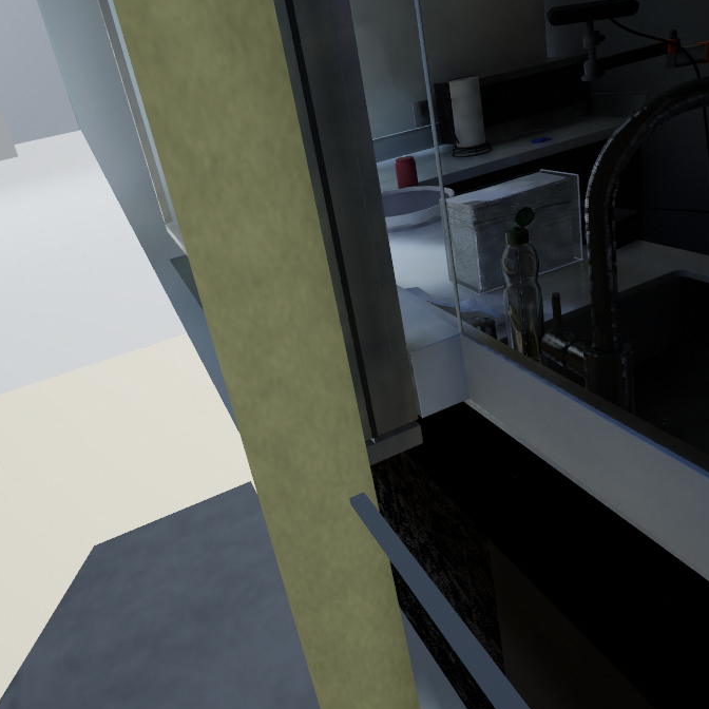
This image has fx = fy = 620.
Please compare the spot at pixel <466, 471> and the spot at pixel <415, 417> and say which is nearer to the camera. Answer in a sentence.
The closer one is the spot at pixel <415, 417>.
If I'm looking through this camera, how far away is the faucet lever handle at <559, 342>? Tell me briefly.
Around 77.8 cm.
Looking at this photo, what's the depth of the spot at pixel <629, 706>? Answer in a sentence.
The spot at pixel <629, 706> sits about 77.5 cm away.
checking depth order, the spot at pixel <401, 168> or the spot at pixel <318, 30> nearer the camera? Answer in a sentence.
The spot at pixel <318, 30> sits closer.
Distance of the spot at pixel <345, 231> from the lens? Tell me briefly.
71.3 cm.
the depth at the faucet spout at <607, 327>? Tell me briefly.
Close to 68.6 cm.
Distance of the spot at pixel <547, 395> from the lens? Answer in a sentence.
The camera is 69.1 cm from the spot at pixel <547, 395>.
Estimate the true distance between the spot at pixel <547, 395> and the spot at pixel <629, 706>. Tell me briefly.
Estimated: 39.3 cm.
